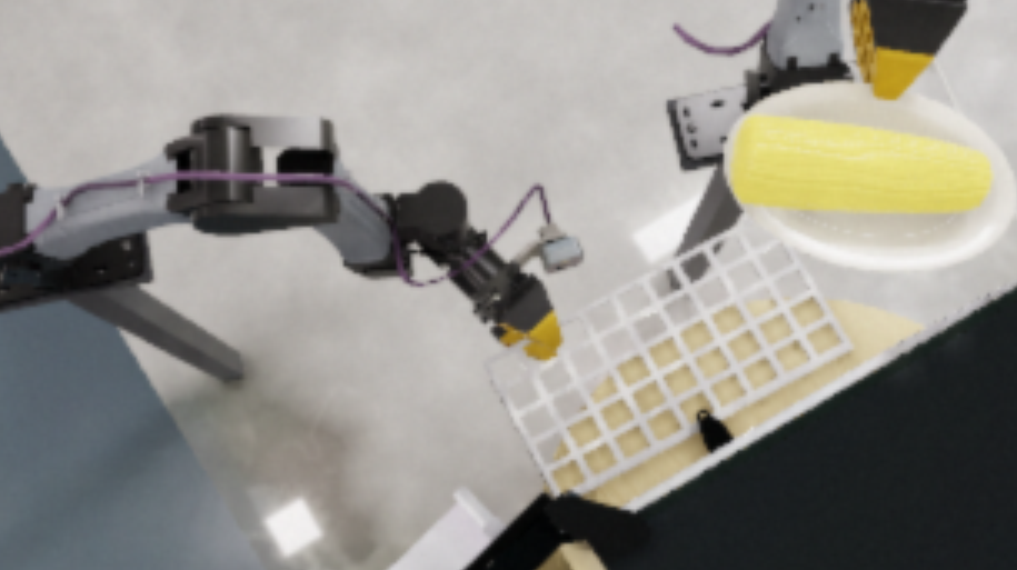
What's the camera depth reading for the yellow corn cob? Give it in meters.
0.663 metres.
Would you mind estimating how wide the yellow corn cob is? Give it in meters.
0.053 metres.
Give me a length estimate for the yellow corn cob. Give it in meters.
0.158 metres.
